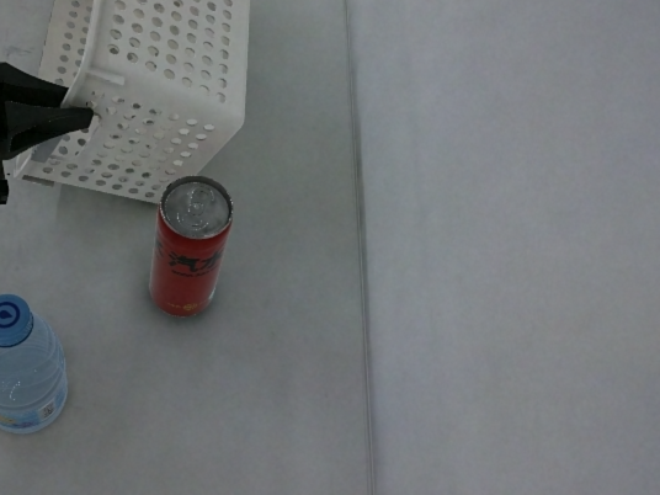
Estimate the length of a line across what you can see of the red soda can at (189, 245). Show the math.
True size ≈ 5.5 cm
Edge pixels: (155, 237), (223, 254)
Size in the image = √((223 - 155)² + (254 - 237)²) = 70 px
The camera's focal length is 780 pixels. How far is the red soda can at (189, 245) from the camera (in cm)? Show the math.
Depth = focal length × true size / size in the image = 780 × 5.5 / 70 = 61.3 cm
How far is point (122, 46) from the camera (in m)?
0.597
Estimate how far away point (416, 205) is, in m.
0.610
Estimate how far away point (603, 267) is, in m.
0.348
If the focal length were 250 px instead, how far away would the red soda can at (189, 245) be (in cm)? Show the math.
Depth = focal length × true size / size in the image = 250 × 5.5 / 70 = 19.6 cm
